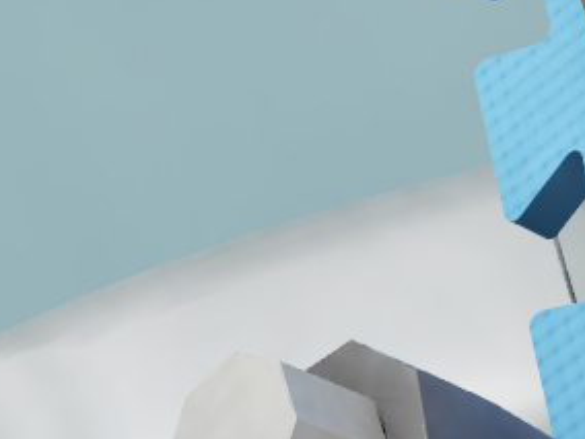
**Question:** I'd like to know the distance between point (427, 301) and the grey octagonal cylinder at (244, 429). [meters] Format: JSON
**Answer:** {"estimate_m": 0.277}

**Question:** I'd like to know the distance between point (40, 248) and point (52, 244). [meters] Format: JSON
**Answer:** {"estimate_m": 0.008}

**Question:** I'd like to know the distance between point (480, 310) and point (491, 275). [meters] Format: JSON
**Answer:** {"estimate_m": 0.008}

